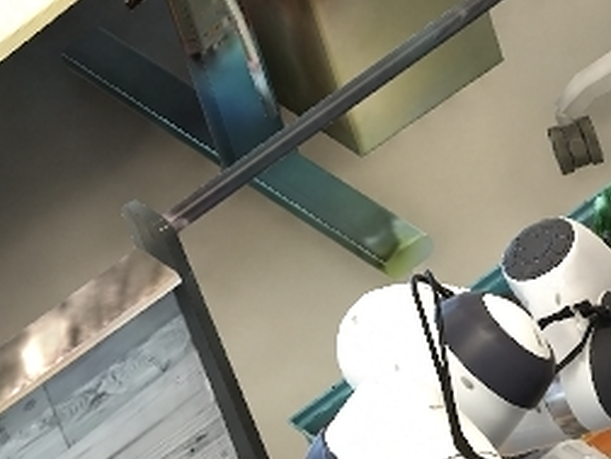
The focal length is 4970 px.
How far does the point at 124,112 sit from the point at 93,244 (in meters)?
0.253

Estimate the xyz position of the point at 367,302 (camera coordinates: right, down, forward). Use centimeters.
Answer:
(4.8, 5.6, 385.9)

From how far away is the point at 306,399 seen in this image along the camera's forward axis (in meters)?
5.678

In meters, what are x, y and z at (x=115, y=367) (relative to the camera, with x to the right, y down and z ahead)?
(-0.162, 0.118, 4.229)

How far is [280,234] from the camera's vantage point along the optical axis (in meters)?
5.928

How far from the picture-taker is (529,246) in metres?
4.162

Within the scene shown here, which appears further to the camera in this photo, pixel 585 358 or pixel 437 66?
pixel 437 66

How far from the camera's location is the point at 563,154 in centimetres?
582.7

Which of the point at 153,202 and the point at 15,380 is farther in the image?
the point at 153,202

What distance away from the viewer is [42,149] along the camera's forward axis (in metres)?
6.191

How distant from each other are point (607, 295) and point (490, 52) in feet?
6.289

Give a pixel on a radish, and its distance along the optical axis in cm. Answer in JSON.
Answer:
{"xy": [600, 219], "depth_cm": 457.7}

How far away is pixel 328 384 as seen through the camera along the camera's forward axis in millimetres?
5687

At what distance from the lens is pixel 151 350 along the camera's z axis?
424.6 cm

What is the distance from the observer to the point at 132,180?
239.77 inches

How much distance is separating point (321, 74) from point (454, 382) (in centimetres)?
224.1

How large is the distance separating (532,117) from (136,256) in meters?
1.796
